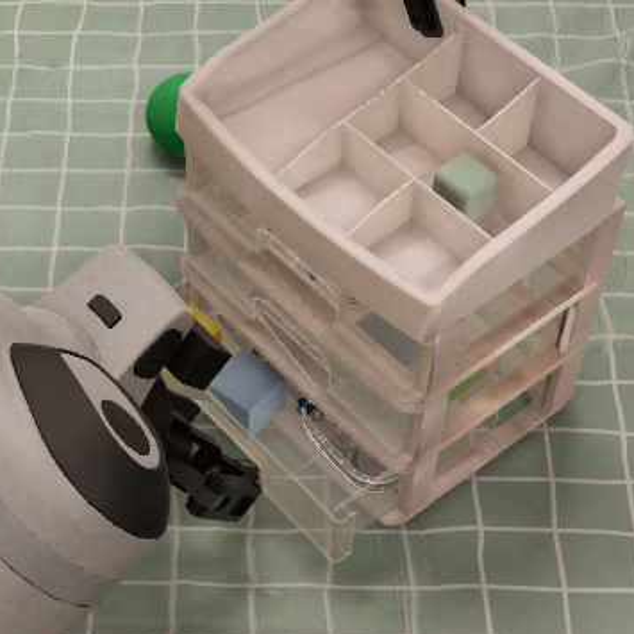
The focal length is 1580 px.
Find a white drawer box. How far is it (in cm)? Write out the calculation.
Position in the image: (349, 211)
Endpoints: (198, 403), (558, 74)
Span in pixels = sqrt((558 - 198)^2 + (403 - 74)^2) = 488 px
Real span ≈ 28.9 cm
Distance from the camera = focal length * real span / span in pixels = 1580 * 28.9 / 488 = 93.6 cm
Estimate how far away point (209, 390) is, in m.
1.007
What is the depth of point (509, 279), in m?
0.850
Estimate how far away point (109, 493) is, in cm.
68.8
